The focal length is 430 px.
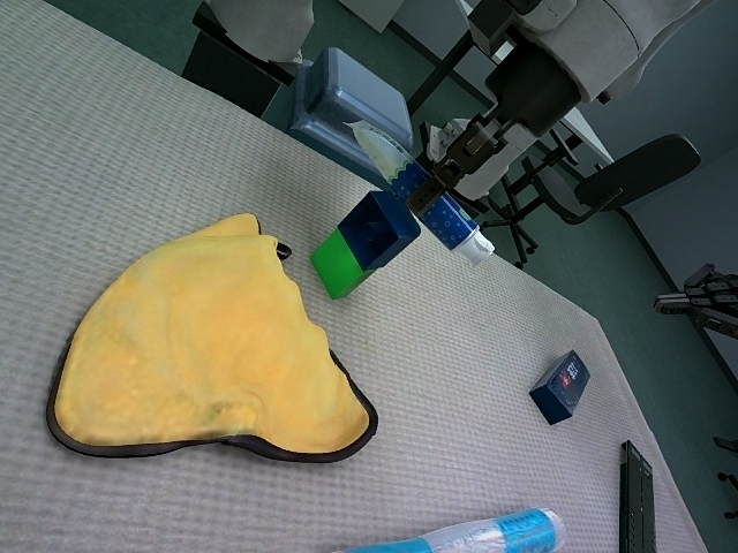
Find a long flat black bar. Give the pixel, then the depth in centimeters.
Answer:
[639,487], 69.8 centimeters

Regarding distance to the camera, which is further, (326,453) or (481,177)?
(481,177)

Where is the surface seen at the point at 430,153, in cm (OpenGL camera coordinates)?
(13.2, 26.2, -91.8)

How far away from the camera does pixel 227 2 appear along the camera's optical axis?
0.665 metres

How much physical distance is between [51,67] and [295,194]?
28.9cm

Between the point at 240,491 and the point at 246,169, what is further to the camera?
the point at 246,169

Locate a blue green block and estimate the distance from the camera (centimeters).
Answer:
(377, 212), 50.0 centimeters

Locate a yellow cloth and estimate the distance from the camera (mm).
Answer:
(188, 369), 334 mm

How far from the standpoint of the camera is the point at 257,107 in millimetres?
762

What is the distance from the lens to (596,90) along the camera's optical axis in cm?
35.8

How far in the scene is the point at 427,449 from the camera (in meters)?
0.483

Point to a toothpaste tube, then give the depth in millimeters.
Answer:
(376, 141), 421 millimeters

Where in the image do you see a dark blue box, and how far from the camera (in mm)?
[565, 383], 691 mm

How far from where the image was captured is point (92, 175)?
41.0 centimetres

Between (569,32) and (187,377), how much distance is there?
0.397 meters

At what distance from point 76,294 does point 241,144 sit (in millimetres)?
300

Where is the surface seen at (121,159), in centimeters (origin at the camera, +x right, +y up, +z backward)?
(-25.3, 12.0, -44.1)

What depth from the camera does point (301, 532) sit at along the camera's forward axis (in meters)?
0.349

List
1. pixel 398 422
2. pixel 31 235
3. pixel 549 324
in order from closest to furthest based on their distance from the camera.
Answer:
pixel 31 235, pixel 398 422, pixel 549 324

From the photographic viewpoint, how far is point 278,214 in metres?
0.543

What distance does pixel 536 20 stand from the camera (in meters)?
0.342

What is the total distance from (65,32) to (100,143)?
167 millimetres
